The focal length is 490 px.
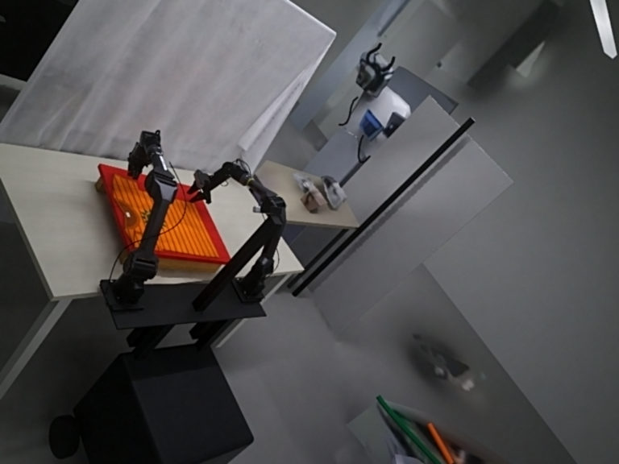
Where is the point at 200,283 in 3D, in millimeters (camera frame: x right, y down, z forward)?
(-454, 213, 2036)

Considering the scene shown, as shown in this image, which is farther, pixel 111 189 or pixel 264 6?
pixel 264 6

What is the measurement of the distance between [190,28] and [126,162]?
2.303 ft

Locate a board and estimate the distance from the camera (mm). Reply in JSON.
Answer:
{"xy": [180, 263], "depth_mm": 1949}

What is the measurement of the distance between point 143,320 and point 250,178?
726 millimetres

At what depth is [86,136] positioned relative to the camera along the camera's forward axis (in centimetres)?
202.0

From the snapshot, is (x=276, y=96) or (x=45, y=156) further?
(x=276, y=96)

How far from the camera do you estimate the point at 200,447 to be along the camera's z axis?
174.1 centimetres

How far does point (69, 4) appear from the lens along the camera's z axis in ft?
5.760

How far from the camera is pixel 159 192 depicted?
159.5 cm

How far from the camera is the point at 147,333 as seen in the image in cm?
177.5

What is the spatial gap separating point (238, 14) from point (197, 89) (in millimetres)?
377

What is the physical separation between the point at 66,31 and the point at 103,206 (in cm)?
64.6

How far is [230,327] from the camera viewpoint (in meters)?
2.839

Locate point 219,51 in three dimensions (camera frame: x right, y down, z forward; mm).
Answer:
(-380, -764, 2067)

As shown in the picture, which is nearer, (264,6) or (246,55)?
(264,6)

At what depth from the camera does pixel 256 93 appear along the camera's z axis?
2.411 meters

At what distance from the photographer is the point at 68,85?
5.879ft
